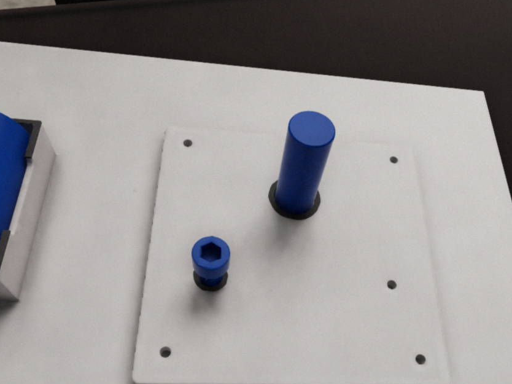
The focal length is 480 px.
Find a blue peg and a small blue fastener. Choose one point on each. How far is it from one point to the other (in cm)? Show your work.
Blue peg: at (309, 164), depth ≈ 16.6 cm
Small blue fastener: at (214, 265), depth ≈ 15.9 cm
Offset in the image plane ≈ 4.7 cm
Depth offset = 16.6 - 15.9 = 0.7 cm
Distance = √(offset in the image plane² + depth offset²) = √(4.7² + 0.7²) = 4.8 cm
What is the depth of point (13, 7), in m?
1.30
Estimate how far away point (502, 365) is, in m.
0.19
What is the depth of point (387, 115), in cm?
23.7
